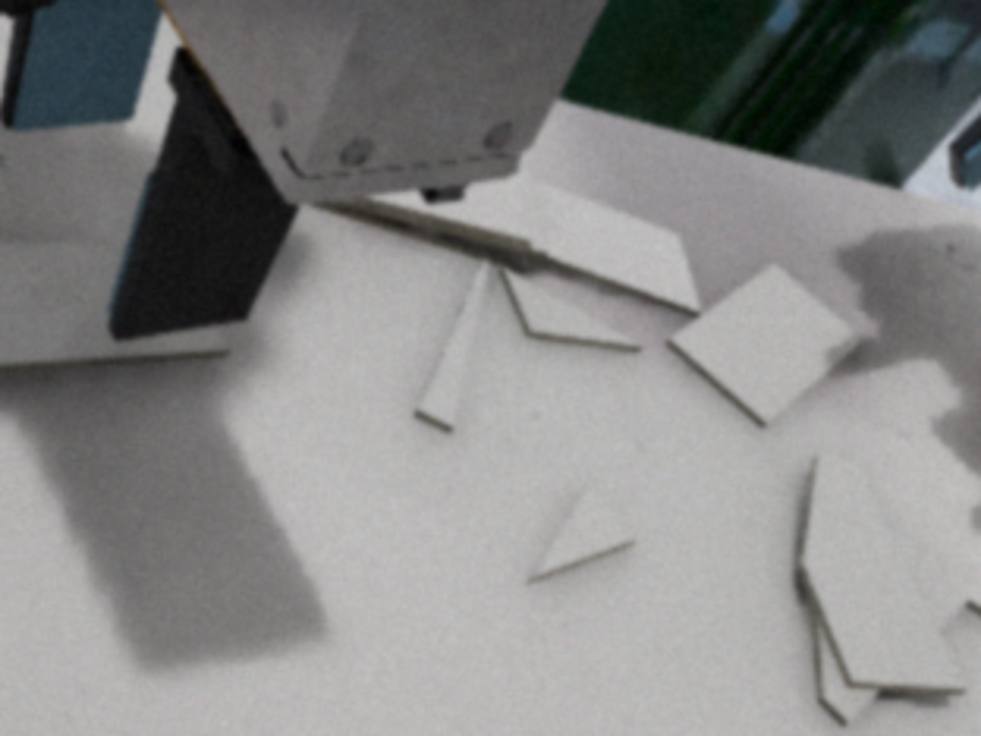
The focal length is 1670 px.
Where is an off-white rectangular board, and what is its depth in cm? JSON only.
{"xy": [781, 347], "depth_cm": 48.7}
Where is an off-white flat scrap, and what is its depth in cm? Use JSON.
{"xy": [869, 655], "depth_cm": 40.3}
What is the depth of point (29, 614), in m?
0.315
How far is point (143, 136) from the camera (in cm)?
43.2
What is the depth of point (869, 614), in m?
0.413
